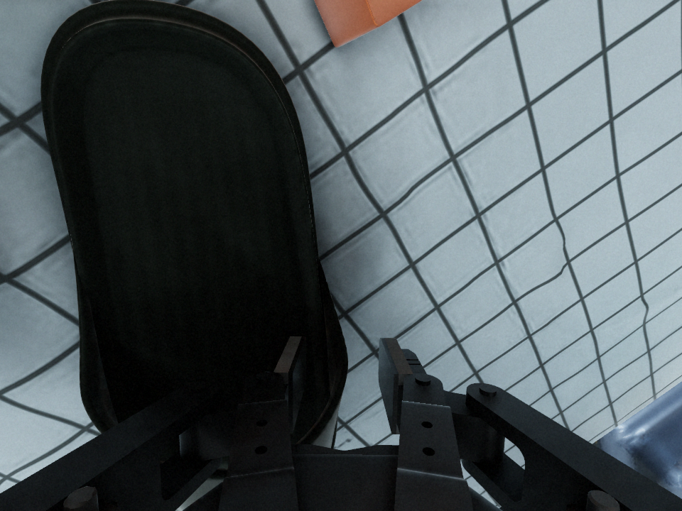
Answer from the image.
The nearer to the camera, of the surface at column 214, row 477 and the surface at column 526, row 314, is the surface at column 214, row 477.
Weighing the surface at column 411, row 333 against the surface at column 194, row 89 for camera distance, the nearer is the surface at column 194, row 89.
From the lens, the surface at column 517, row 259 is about 0.213 meters away.
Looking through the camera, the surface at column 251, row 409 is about 0.083 meters away.
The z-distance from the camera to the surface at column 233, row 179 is 0.133 meters.
